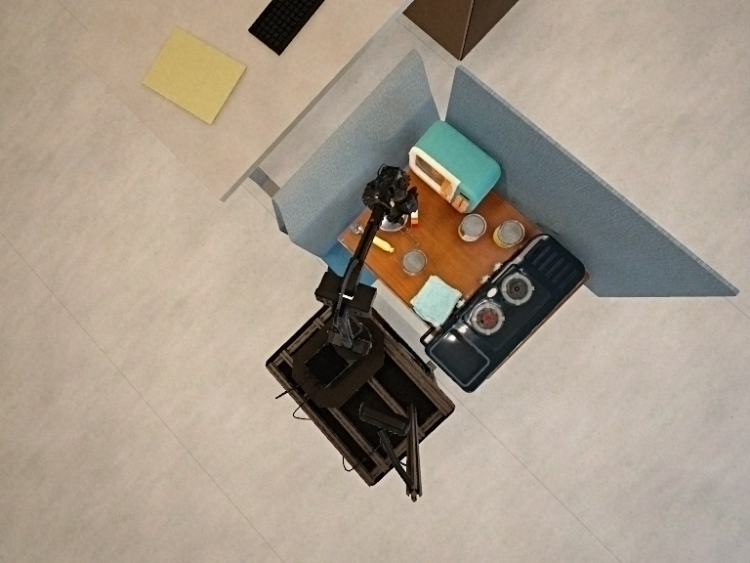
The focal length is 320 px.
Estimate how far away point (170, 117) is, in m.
1.02
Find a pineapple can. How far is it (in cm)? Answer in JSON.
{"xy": [508, 234], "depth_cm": 87.9}
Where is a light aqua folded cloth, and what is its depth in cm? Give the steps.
Pixel: (432, 306)
Opposite edges: (422, 318), (446, 284)
Span in the image = √((446 - 422)² + (318 - 284)²) = 42 px
Real span ≈ 11.9 cm
Depth = focal length × real span / span in the image = 320 × 11.9 / 42 = 90.7 cm
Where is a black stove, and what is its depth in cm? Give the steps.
Pixel: (469, 342)
Opposite edges: (442, 369), (564, 247)
Span in the image = √((564 - 442)² + (369 - 247)²) = 173 px
Real span ≈ 46.5 cm
Depth = focal length × real span / span in the image = 320 × 46.5 / 173 = 86.0 cm
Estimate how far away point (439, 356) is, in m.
0.92
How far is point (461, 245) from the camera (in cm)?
93.8
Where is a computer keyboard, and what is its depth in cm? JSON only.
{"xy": [277, 21], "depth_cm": 98.0}
